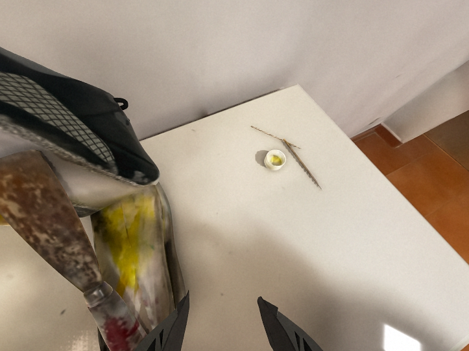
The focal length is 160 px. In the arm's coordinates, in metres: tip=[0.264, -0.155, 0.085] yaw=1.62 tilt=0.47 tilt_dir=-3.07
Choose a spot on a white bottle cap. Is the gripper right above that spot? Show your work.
White bottle cap: pixel (271, 160)
Where the gripper would land: (225, 270)
Gap right in the image ≈ 0.080 m
Gap up in the image ≈ 0.159 m
Image right, in the arm's axes = (cos(yaw), sin(yaw)) = (cos(1.62), sin(1.62)) = (-0.049, 0.999)
Image up, in the arm's axes = (-sin(yaw), cos(yaw)) = (-0.999, -0.049)
Move = gap right × image right + gap up × image up = 0.080 × (-0.049, 0.999) + 0.159 × (-0.999, -0.049) = (-0.163, 0.072) m
New position = tip + move = (0.264, -0.155) + (-0.163, 0.072) = (0.101, -0.083) m
Length of the move = √((-0.163)² + 0.072²) = 0.178 m
Lined up (within 0.02 m)? 0.178 ≥ 0.02, so no
